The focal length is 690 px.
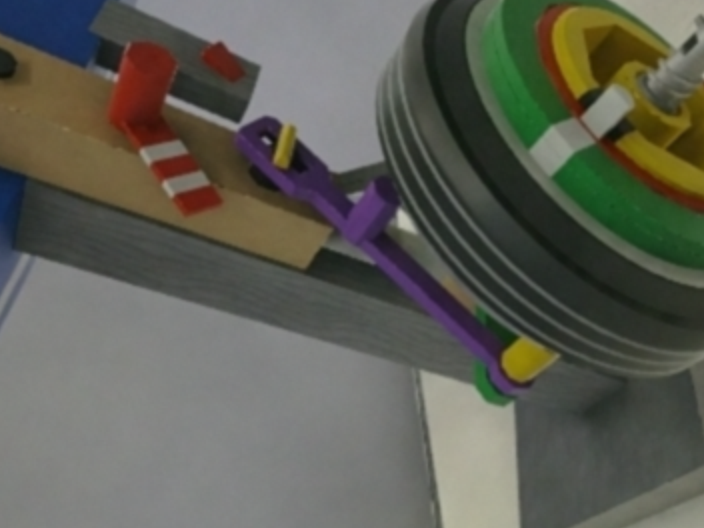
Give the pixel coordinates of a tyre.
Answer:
[597, 311]

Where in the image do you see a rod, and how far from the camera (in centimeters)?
(371, 223), 24.8 centimeters

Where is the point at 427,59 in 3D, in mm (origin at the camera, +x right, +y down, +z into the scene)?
(24, -63, 210)

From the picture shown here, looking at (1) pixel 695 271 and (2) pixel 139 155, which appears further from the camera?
(2) pixel 139 155

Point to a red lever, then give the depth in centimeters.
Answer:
[147, 97], 24.2 centimeters

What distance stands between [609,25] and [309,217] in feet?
0.433

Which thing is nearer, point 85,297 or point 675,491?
point 675,491

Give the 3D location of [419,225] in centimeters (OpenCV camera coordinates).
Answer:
(2.2, -1.2, 20.8)

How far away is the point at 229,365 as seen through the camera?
0.619 m

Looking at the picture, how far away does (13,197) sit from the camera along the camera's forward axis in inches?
10.36

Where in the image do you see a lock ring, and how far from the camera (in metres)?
[607, 121], 0.189 metres

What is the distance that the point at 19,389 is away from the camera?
523mm

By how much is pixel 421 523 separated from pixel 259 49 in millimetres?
576

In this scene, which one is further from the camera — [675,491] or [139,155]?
[675,491]

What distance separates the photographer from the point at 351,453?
1.951 ft

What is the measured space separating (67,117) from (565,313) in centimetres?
17.6

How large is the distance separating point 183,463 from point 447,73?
0.402 m

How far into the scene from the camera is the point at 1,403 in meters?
0.510

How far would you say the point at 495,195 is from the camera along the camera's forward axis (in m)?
0.187

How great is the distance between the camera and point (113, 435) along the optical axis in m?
0.522

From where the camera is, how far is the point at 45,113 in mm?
248
